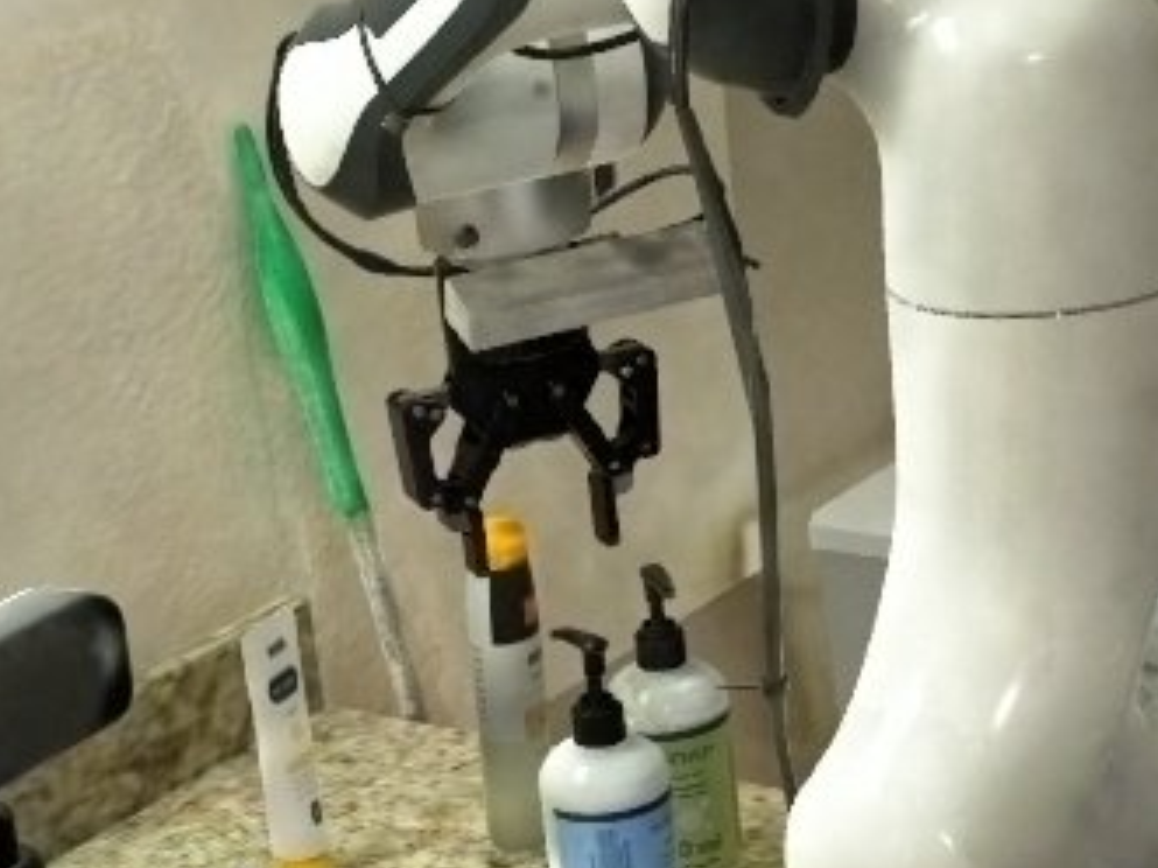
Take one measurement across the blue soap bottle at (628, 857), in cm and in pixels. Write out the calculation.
Physical size ≈ 6.7 cm
Edge pixels: (550, 866), (678, 852)
Size in pixels = √((678 − 550)² + (866 − 852)²) = 129 px
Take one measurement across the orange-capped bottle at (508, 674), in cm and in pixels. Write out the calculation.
Physical size ≈ 16.8 cm
Edge pixels: (499, 571), (524, 850)
Size in pixels = √((524 − 499)² + (850 − 571)²) = 280 px
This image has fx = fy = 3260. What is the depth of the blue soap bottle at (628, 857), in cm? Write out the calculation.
Depth = focal length × physical size / size in pixels = 3260 × 6.7 / 129 = 169.3 cm
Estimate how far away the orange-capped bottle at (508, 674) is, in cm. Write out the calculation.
Depth = focal length × physical size / size in pixels = 3260 × 16.8 / 280 = 195.6 cm
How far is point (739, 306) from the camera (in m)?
1.11
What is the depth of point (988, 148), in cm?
107.0
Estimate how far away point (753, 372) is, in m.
1.11
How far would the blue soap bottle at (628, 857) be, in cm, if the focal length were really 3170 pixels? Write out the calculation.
Depth = focal length × physical size / size in pixels = 3170 × 6.7 / 129 = 164.6 cm
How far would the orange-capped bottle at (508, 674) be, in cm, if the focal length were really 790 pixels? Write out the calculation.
Depth = focal length × physical size / size in pixels = 790 × 16.8 / 280 = 47.4 cm
